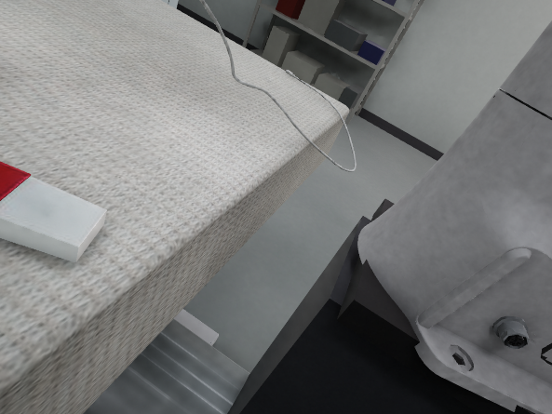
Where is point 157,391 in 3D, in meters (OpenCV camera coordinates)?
(-0.166, 0.259, 0.485)

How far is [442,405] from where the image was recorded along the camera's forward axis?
0.808 feet

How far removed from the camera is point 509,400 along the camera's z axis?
0.675ft

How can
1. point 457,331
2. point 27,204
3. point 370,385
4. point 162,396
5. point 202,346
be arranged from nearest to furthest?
point 27,204, point 457,331, point 370,385, point 162,396, point 202,346

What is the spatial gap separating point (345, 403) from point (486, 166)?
21.0 cm

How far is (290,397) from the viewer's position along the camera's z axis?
30.6cm

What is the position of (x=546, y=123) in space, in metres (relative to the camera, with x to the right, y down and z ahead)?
(0.139, -0.043, 0.182)

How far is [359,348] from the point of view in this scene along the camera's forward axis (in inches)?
10.00

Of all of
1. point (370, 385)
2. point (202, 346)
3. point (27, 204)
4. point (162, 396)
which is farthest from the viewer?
point (202, 346)

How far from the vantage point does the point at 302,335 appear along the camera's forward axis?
271 mm

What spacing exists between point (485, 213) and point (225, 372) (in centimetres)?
45.1

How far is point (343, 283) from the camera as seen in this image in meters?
0.265

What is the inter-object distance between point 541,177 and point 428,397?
0.167m

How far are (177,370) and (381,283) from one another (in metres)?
0.390

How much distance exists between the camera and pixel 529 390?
0.706 feet

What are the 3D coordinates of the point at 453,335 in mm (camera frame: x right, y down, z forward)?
(113, 82, 222)

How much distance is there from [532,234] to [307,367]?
188 millimetres

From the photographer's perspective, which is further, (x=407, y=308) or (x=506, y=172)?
(x=407, y=308)

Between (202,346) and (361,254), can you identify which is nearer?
(361,254)

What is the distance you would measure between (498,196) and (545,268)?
0.044m

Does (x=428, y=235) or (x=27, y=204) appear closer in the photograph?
(x=27, y=204)

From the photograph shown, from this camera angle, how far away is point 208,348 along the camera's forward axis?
0.548 m

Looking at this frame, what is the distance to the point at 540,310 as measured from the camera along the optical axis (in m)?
0.200
